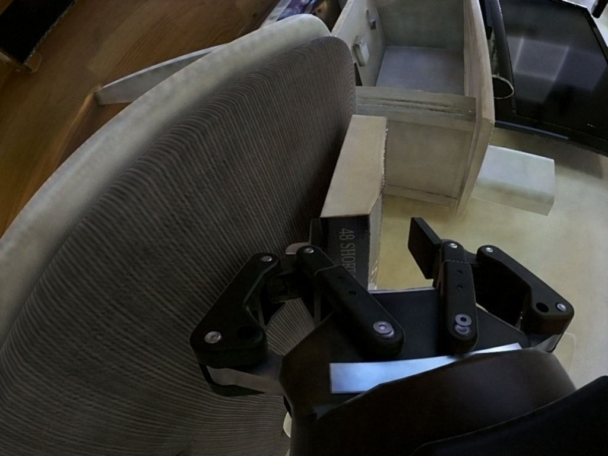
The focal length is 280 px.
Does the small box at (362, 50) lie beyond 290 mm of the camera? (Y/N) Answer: Y
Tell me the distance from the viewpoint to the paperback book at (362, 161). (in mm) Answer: 153 mm
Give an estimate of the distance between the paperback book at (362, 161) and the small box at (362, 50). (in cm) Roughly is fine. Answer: 59 cm
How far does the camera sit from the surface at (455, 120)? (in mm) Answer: 316 mm
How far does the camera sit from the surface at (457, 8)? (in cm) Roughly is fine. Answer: 54 cm
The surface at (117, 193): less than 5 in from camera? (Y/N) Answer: Y
